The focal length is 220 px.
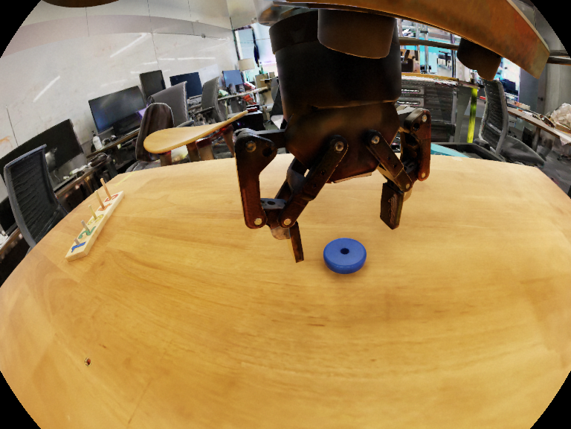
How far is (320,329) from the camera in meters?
0.14

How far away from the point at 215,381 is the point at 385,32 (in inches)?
7.38

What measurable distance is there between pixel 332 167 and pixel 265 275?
113mm

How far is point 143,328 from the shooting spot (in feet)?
0.50

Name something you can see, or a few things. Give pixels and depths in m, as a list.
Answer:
- stool [181,138]: 0.674 m
- blue disc [337,251]: 0.188 m

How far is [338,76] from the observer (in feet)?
0.28

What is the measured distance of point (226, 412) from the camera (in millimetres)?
98

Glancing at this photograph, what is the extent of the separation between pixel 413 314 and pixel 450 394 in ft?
0.22

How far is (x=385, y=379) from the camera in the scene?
0.10 meters

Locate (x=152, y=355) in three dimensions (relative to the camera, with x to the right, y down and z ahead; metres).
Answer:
(-0.106, 0.112, 0.132)

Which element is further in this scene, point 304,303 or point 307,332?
point 304,303

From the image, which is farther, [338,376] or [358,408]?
[338,376]

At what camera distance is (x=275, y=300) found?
0.17 m

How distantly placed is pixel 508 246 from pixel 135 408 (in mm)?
369

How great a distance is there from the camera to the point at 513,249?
14.8cm

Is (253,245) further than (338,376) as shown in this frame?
Yes

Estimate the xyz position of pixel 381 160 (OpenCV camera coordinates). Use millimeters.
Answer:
(63, -35, 134)

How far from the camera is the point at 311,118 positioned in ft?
0.38
